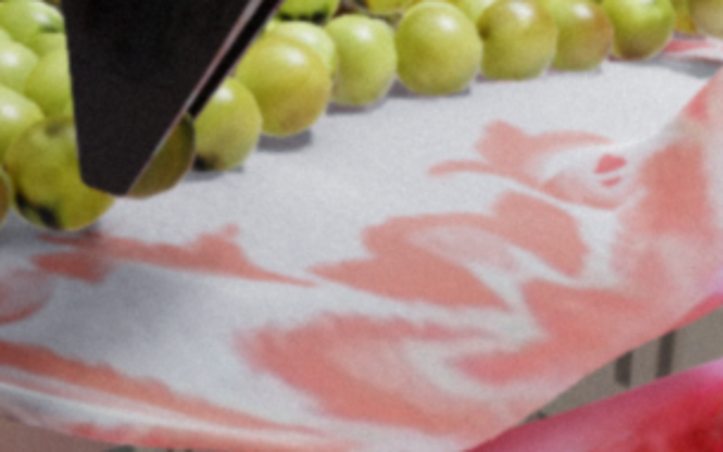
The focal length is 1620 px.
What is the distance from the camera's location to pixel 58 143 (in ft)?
1.44

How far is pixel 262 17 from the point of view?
0.38 metres

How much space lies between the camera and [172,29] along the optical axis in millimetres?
340

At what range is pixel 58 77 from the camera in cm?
50.3

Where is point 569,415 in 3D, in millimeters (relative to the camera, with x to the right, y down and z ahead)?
(58, 53, 454)

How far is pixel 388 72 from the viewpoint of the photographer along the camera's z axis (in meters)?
0.57

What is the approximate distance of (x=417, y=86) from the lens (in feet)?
1.93

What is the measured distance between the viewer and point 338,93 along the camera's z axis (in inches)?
22.51

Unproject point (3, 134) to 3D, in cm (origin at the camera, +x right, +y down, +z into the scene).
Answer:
(-10.0, -2.6, 45.7)

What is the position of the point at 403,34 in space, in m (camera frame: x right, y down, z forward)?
(0.015, -0.069, 0.586)

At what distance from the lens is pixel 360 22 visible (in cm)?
57.2

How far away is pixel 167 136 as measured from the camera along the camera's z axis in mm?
364
